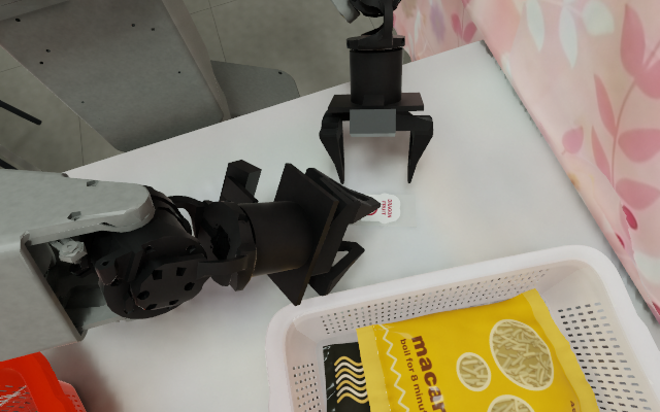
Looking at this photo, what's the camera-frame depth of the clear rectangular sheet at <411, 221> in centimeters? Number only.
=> 55
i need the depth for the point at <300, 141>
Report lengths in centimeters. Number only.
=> 61
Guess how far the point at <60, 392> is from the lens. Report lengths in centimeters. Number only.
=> 41
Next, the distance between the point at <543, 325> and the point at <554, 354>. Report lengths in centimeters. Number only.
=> 3
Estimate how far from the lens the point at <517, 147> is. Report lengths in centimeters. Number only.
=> 58
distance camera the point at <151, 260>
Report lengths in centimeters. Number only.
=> 24
